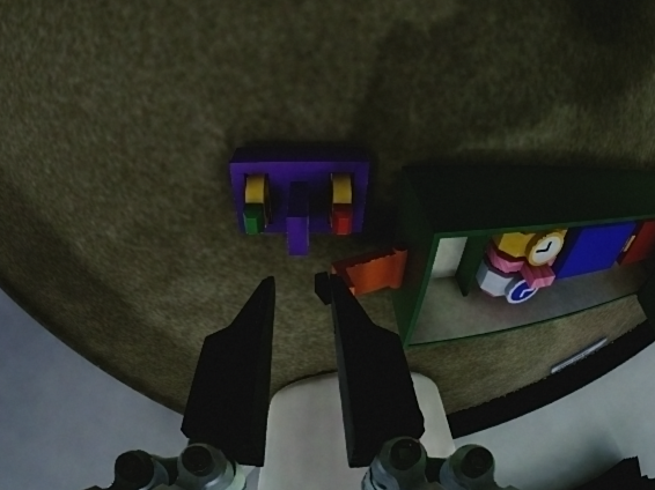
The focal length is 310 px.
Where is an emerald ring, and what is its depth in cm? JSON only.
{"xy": [252, 210], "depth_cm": 12.8}
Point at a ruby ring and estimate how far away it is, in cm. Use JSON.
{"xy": [338, 193], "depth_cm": 13.3}
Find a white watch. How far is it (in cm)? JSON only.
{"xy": [487, 274], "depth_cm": 16.1}
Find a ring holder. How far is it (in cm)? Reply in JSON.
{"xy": [287, 183], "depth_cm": 14.0}
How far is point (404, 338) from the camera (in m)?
0.159
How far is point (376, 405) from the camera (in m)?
0.053
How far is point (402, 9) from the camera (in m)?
0.107
